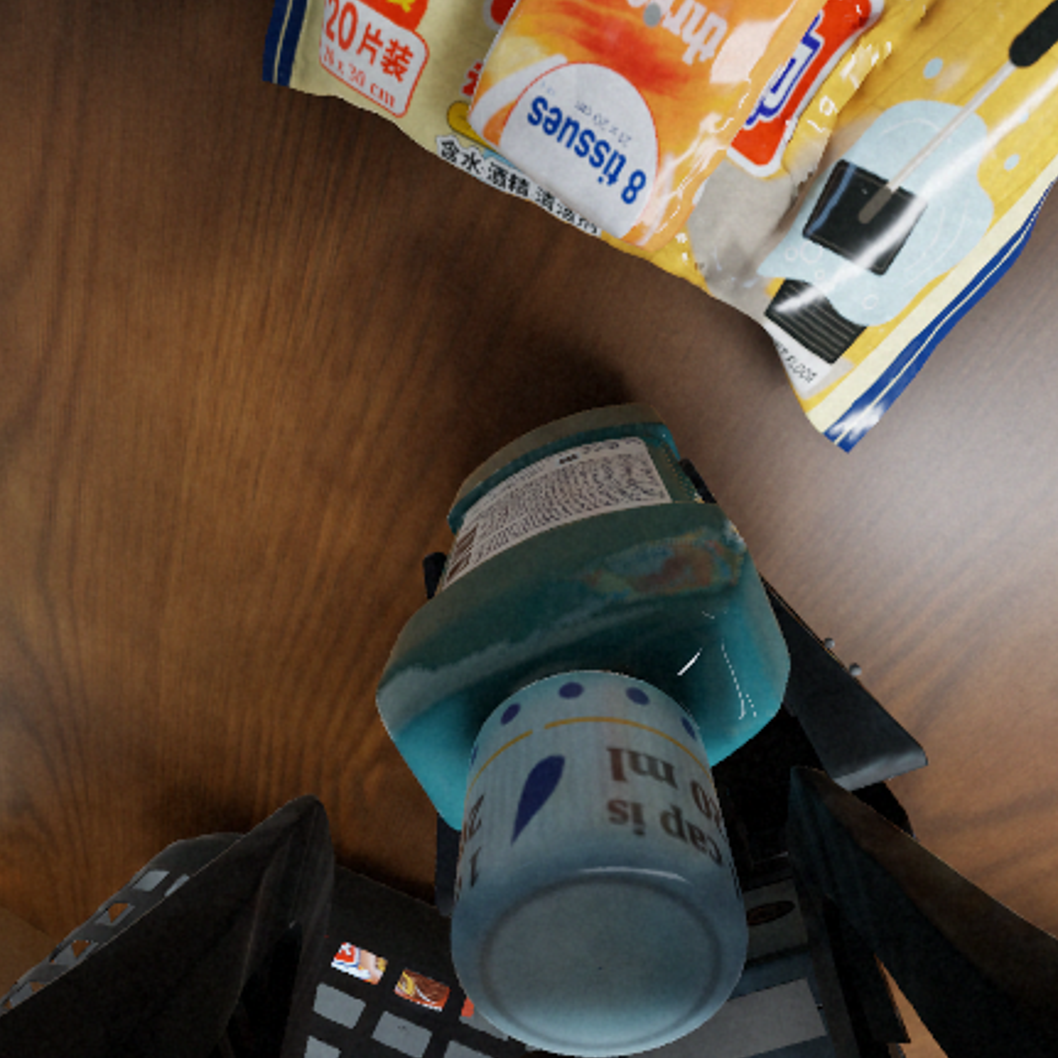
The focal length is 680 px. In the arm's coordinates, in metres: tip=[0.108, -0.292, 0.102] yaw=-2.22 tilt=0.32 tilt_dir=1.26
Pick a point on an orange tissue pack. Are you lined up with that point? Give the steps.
Orange tissue pack: at (605, 87)
Where the gripper would land: (680, 458)
Gap right in the picture ≈ -0.015 m
Gap up in the picture ≈ 0.094 m
Picture right, in the arm's axes = (cos(yaw), sin(yaw)) = (cos(-2.22), sin(-2.22)) = (-0.605, -0.797)
Picture up, in the arm's axes = (-sin(yaw), cos(yaw)) = (0.797, -0.605)
Move = gap right × picture right + gap up × picture up = -0.015 × (-0.605, -0.797) + 0.094 × (0.797, -0.605) = (0.084, -0.045) m
Goal = tip + move = (0.108, -0.292) + (0.084, -0.045) = (0.192, -0.337) m
Distance to move = √(0.084² + (-0.045)²) = 0.095 m
Lined up (within 0.02 m)? 0.095 ≥ 0.02, so no
